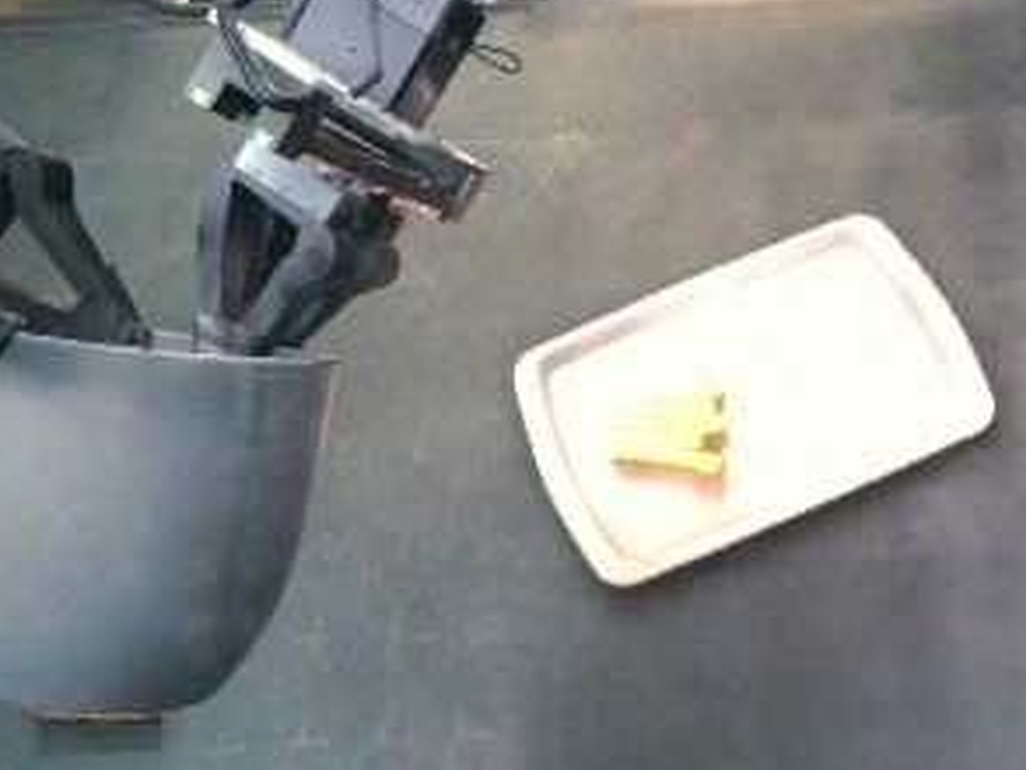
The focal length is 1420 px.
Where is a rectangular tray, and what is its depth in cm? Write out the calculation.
Position in the image: (856, 365)
Endpoints: (546, 483), (948, 307)
Size in pixels = √((948 - 546)² + (483 - 307)²) = 439 px
Actual size ≈ 22.4 cm
Distance = focal length × actual size / size in pixels = 1420 × 22.4 / 439 = 72.5 cm
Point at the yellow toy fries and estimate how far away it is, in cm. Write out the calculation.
Position in the image: (653, 435)
Endpoints: (612, 419), (727, 429)
Size in pixels = √((727 - 612)² + (429 - 419)²) = 115 px
Actual size ≈ 5.9 cm
Distance = focal length × actual size / size in pixels = 1420 × 5.9 / 115 = 72.9 cm
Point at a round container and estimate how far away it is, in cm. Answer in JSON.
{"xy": [40, 582], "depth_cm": 39.1}
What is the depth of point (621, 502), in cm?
71.0
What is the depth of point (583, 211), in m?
0.800
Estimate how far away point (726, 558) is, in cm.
69.2
